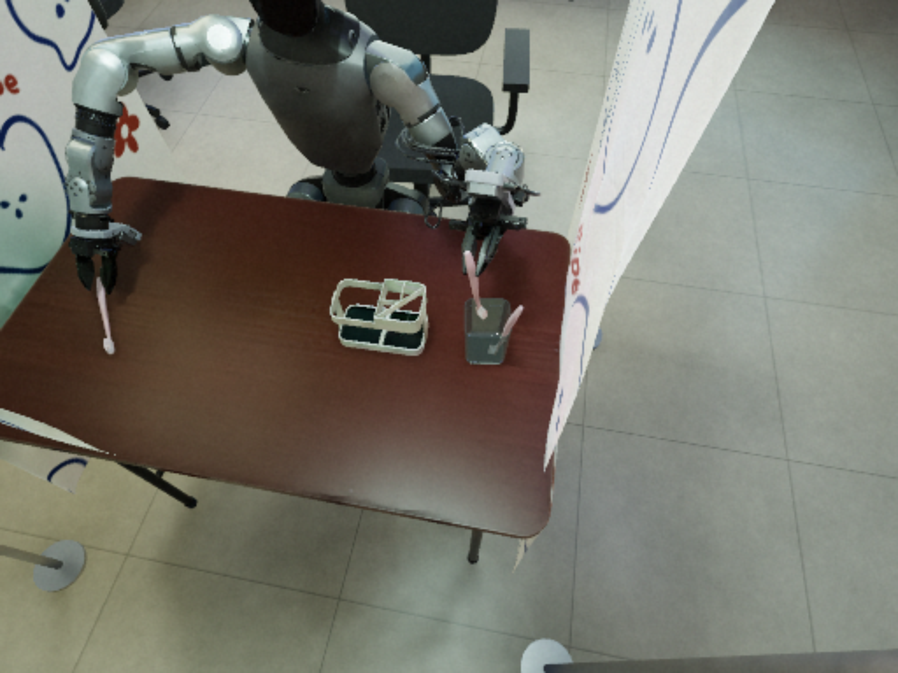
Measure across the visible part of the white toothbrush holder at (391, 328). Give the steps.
Real size ≈ 16.4 cm
Edge pixels: (330, 308), (427, 320)
Size in pixels = √((427 − 330)² + (320 − 308)²) = 98 px
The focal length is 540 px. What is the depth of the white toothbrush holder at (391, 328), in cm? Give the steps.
Distance = focal length × real size / size in pixels = 540 × 16.4 / 98 = 90.4 cm
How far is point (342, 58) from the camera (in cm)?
83.4
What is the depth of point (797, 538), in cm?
149.5
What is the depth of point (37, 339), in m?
0.979
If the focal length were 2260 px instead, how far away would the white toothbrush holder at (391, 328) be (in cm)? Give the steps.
Distance = focal length × real size / size in pixels = 2260 × 16.4 / 98 = 378.2 cm
